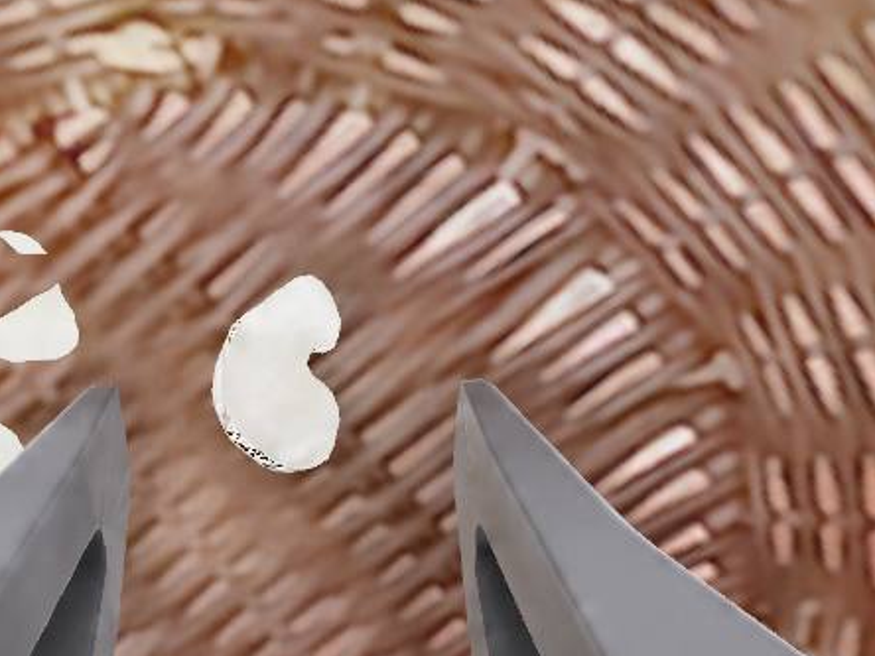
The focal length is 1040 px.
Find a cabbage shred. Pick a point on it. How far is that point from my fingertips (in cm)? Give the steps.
Where the fingertips would meet: at (290, 426), depth ≈ 11.3 cm
Cabbage shred: at (245, 383), depth ≈ 12.8 cm
Ahead = object depth − fingertip depth = 12.8 − 11.3 = 1.5 cm
Right of the fingertips ≈ -0.6 cm
Down from the fingertips ≈ -0.3 cm
Straight-line distance = √(ahead² + right² + down²) = √(1.5² + (-0.6)² + (-0.3)²) = 1.6 cm
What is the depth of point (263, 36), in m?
0.122
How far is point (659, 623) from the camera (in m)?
0.065
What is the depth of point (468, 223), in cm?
13.0
